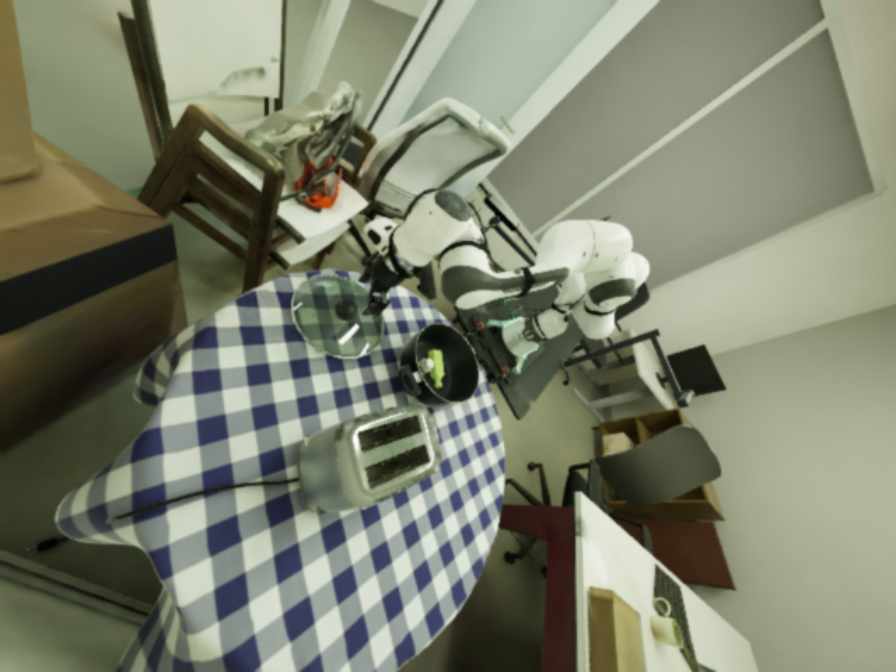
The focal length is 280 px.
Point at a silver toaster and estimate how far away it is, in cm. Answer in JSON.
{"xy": [357, 448], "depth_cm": 47.1}
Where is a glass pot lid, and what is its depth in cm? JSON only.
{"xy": [318, 301], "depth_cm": 70.8}
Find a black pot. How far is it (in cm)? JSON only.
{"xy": [455, 385], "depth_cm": 93.2}
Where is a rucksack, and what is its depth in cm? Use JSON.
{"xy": [308, 122], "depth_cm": 93.6}
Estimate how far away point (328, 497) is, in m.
0.480
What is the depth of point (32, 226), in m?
0.451
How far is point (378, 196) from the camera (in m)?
1.321
